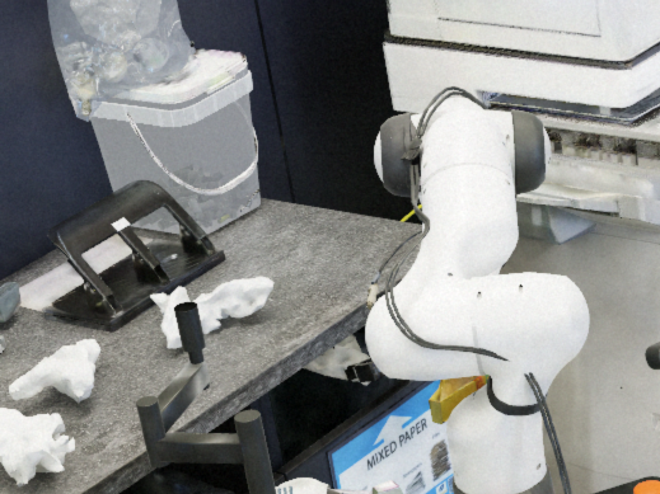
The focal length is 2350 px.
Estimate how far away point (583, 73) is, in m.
3.77
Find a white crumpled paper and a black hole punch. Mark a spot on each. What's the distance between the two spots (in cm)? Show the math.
White crumpled paper: pixel (71, 379), depth ≈ 324.2 cm
Black hole punch: pixel (125, 278), depth ≈ 362.6 cm
Gap across the image ≈ 16.2 cm
Depth gap = 362.6 − 324.2 = 38.4 cm
Total distance = √(gap across the image² + depth gap²) = √(16.2² + 38.4²) = 41.7 cm
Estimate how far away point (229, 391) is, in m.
3.27
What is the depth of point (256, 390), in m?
3.31
